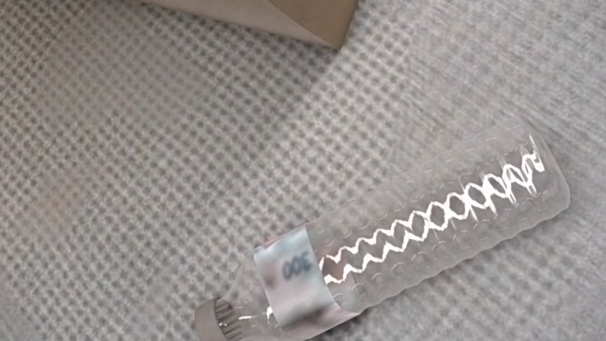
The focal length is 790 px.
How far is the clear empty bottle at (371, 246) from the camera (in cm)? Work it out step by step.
Actual size ≈ 19.3 cm
Endpoints: (218, 323), (552, 156)
Apparent size = √((552 − 218)² + (323 − 156)²) = 373 px
Distance from the camera = focal length × actual size / apparent size = 790 × 19.3 / 373 = 40.9 cm
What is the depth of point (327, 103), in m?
0.478
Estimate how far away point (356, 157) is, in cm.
46.3
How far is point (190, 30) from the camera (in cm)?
52.7
